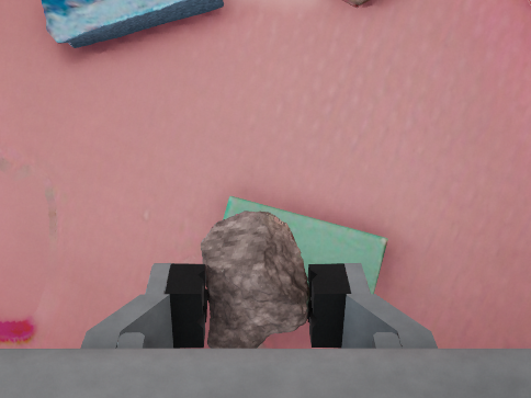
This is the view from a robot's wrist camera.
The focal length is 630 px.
How big is the sideways gap from the hand to the blue block at pixel (136, 8), and which way?
(A) right 0.05 meters
(B) left 0.05 meters
(B) left 0.05 meters
How far into the scene is the blue block at pixel (136, 8), counting from the camera?
(A) 0.06 meters
(B) 0.12 meters
(C) 0.24 meters
(D) 0.51 meters
(C) 0.24 meters
Find how much the blue block at pixel (136, 8) is above or below the end effector axis, per the wrist camera.
(A) up 0.06 meters
(B) down 0.06 meters
(A) up 0.06 meters
